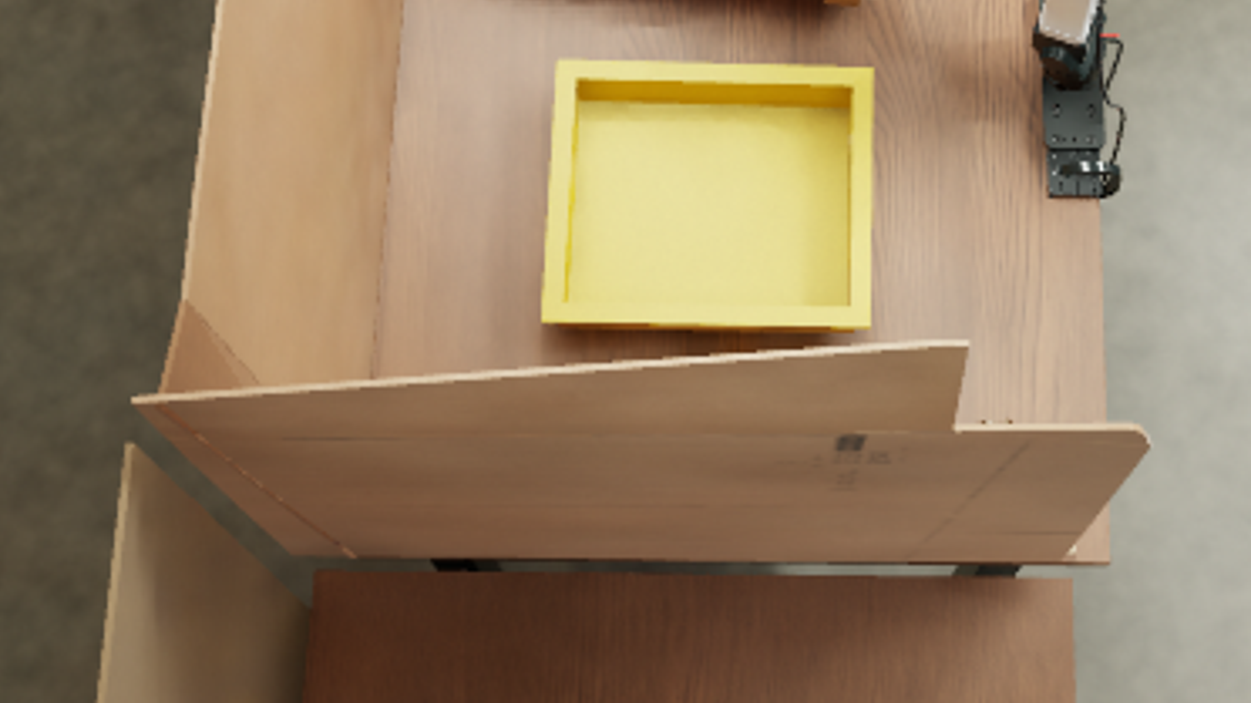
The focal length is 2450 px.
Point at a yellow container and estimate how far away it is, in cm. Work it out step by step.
Location: (728, 237)
Edges: (548, 193), (870, 199)
Size in the image = √((870 - 548)² + (199 - 193)²) = 322 px
Actual size ≈ 35.1 cm
Distance = focal length · actual size / size in the image = 2450 · 35.1 / 322 = 267.1 cm
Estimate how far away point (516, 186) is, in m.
2.753
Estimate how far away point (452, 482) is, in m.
2.192
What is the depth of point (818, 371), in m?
1.913
